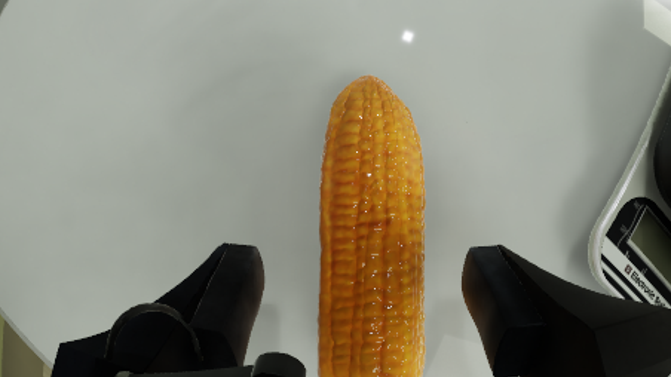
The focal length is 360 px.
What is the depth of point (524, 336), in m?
0.07
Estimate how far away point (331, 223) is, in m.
0.12
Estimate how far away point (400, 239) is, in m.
0.12
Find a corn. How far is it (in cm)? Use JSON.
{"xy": [391, 281], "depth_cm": 11.0}
